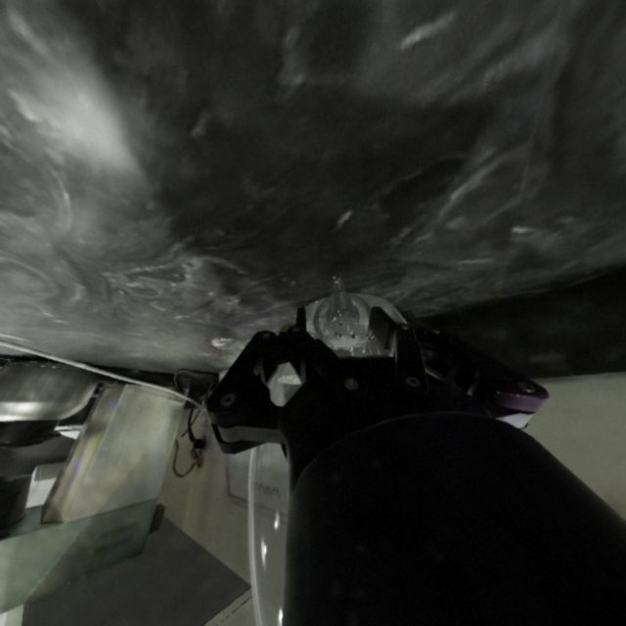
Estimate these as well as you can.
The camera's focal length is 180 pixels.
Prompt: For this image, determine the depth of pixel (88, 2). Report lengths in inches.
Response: About 2.7 in.

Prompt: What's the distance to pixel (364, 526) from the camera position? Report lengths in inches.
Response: About 1.2 in.

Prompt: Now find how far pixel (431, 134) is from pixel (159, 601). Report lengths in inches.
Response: About 32.4 in.

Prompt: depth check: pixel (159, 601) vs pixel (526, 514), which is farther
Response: Pixel (159, 601).

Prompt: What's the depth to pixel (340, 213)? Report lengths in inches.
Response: About 5.6 in.

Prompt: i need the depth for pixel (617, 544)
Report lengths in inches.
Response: About 1.0 in.

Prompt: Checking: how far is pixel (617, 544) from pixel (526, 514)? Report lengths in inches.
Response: About 0.4 in.

